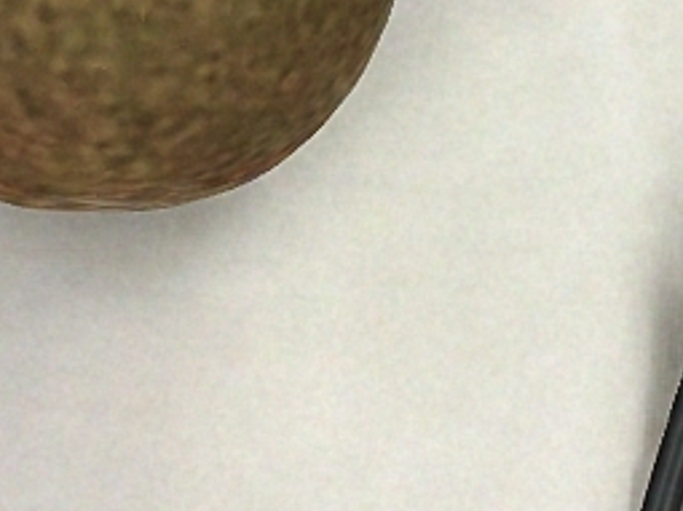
distance camera to pixel column 512, row 156 - 28.4 centimeters.
pixel column 223, row 490 distance to camera - 27.5 centimeters.
camera-to-pixel column 180, row 472 distance - 27.5 centimeters.
pixel column 435, row 399 depth value - 27.7 centimeters.
depth at pixel column 336, row 306 - 27.9 centimeters.
